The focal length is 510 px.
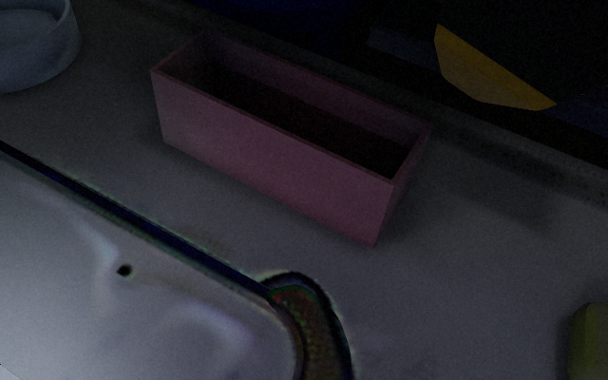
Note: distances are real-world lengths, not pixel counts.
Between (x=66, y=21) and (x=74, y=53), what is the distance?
0.015 meters

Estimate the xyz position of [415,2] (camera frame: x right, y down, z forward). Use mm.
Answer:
(39, -66, 178)

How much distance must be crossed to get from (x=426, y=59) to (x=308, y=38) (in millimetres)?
814

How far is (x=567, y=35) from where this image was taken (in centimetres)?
11.4

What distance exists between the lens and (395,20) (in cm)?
16.9

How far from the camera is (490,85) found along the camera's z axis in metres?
0.136

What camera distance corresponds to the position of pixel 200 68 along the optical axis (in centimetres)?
20.1

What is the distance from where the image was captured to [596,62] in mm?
115

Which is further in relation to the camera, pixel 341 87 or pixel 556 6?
pixel 341 87

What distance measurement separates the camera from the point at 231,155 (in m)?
0.184

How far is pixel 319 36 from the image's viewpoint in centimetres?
93.2

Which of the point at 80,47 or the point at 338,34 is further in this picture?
the point at 338,34

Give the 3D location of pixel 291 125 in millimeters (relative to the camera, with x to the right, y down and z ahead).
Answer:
(-5, -26, 205)

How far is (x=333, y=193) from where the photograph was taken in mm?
168

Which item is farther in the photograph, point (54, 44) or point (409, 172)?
point (54, 44)

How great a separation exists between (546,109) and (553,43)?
0.045m

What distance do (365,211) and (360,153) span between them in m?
0.036
